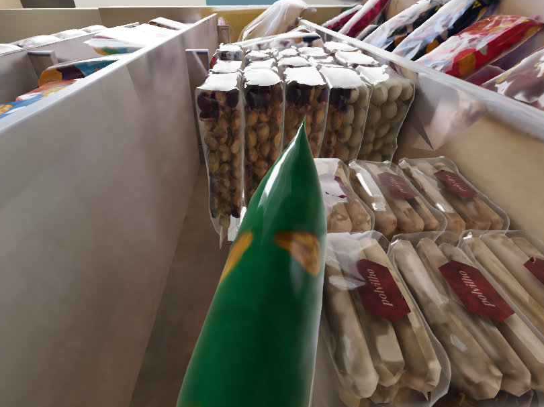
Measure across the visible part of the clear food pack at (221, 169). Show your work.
Real span ≈ 23.8 cm
Endpoints: (217, 73), (224, 237)
Apparent span = sqrt((224 - 217)^2 + (237 - 73)^2) = 164 px
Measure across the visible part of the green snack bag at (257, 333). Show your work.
Real span ≈ 5.2 cm
Endpoints: (204, 322), (316, 346)
Apparent span = sqrt((316 - 204)^2 + (346 - 322)^2) = 115 px
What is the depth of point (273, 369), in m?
0.101
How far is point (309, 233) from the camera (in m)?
0.147
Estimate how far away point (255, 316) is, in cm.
11.1
